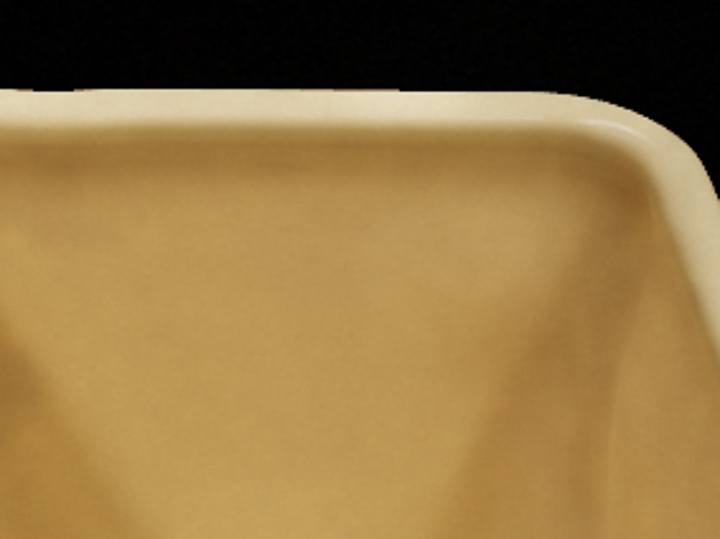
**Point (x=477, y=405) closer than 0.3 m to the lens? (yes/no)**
Yes

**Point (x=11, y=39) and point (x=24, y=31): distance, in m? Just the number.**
0.012

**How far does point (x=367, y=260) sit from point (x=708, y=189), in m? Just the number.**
0.035

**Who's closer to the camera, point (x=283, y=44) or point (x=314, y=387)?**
point (x=314, y=387)

